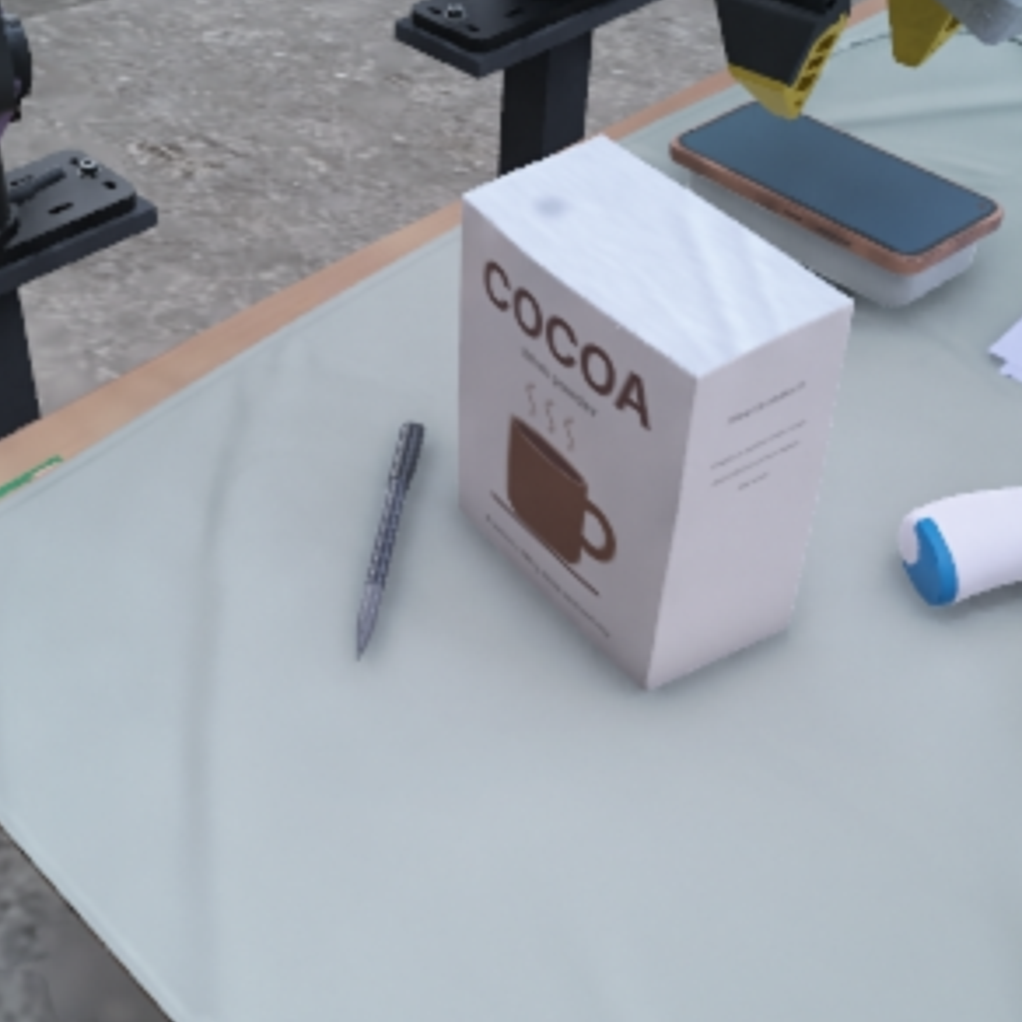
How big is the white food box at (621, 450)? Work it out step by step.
True span ≈ 18.3 cm
Edges: (587, 636), (671, 179)
Apparent span = √((671 - 587)² + (636 - 179)²) = 465 px
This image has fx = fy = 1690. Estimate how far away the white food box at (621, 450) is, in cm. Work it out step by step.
Distance from the camera = focal length · true span / apparent span = 1690 · 18.3 / 465 = 66.5 cm
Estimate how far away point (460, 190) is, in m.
2.169
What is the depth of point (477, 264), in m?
0.653
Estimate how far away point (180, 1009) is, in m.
0.585
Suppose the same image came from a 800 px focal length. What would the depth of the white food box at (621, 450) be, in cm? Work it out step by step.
Distance from the camera = focal length · true span / apparent span = 800 · 18.3 / 465 = 31.5 cm
